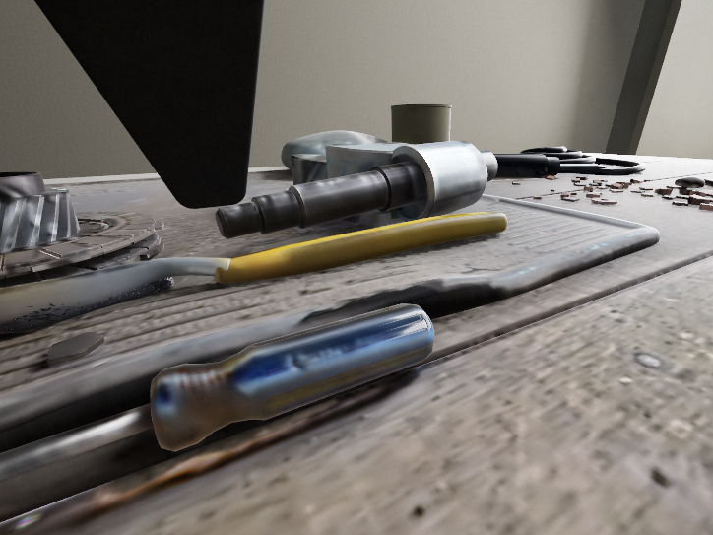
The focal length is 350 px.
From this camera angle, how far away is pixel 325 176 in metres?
0.22

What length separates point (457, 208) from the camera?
0.19 metres

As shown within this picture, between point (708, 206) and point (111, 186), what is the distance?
515 millimetres

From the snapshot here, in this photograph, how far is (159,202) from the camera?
0.29 meters

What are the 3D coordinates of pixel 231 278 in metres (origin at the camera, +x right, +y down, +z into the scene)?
(-0.039, 0.003, 0.122)

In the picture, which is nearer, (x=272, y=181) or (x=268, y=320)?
(x=268, y=320)

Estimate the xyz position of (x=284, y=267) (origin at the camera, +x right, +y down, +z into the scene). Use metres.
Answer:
(-0.024, 0.000, 0.126)

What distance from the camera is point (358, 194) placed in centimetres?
16.0

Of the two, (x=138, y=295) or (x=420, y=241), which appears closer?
(x=138, y=295)

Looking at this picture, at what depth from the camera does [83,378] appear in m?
0.08

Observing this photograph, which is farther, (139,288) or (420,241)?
(420,241)

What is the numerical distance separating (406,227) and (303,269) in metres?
0.04

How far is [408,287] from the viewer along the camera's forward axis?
0.349ft

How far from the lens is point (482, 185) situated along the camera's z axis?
18.8 centimetres

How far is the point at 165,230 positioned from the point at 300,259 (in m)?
0.12

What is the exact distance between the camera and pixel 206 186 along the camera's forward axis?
6.7 cm

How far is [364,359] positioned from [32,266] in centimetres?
11.1

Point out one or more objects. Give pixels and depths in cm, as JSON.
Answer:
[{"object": "screwdriver", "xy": [349, 362], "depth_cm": 7.4}, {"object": "soldering iron", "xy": [539, 163], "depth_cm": 37.3}]
